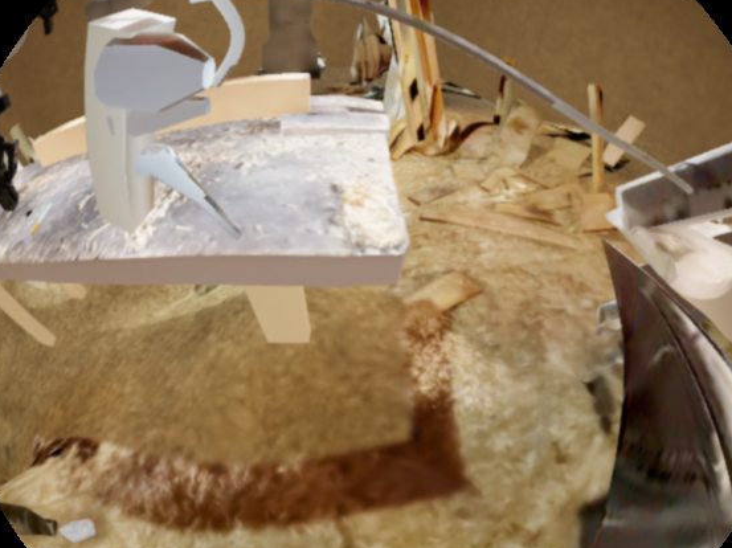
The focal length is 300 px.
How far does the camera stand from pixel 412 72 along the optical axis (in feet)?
3.153

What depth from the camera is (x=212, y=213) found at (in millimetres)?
163

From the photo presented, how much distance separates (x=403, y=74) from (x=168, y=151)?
3.726 feet

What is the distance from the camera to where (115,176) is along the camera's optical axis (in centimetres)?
12.1

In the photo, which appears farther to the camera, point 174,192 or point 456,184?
point 456,184

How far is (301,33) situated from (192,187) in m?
0.675

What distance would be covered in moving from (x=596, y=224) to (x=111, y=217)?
1.134 m

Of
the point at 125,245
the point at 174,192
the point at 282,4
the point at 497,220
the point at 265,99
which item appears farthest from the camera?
the point at 497,220

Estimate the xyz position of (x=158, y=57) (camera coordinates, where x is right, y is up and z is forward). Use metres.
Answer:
(-0.077, 0.081, 0.071)

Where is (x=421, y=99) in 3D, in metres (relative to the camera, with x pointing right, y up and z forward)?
(0.244, 0.786, 1.172)

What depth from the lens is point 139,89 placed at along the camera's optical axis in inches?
2.96

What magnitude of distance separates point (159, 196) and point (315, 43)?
1.923ft

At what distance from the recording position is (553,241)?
0.780 metres

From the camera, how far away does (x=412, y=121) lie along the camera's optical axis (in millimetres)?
1171

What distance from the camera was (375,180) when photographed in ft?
1.115

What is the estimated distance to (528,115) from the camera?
1013mm

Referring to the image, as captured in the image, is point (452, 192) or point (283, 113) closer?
point (283, 113)
